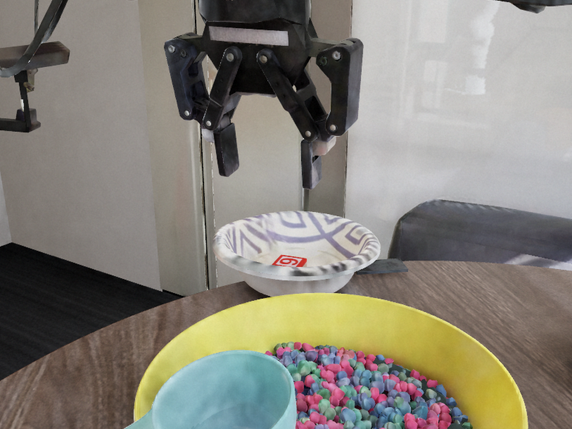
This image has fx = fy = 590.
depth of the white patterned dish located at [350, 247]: 55.5 cm
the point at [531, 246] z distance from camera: 145.8 cm
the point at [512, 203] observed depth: 176.4 cm
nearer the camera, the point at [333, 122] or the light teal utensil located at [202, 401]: the light teal utensil located at [202, 401]
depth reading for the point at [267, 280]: 48.7 cm
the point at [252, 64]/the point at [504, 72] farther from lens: the point at [504, 72]
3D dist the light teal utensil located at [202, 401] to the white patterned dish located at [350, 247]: 30.7 cm
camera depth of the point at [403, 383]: 31.1 cm
